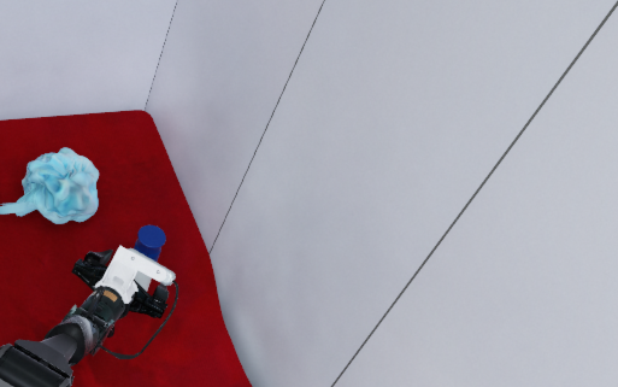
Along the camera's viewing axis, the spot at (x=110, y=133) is 6.2 ft out.
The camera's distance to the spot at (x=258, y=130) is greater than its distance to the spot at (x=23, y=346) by 1.5 ft.
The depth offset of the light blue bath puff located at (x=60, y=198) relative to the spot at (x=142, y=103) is -1.2 ft.
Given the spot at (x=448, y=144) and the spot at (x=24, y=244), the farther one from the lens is the spot at (x=24, y=244).
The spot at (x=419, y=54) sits 3.8 ft from the camera.
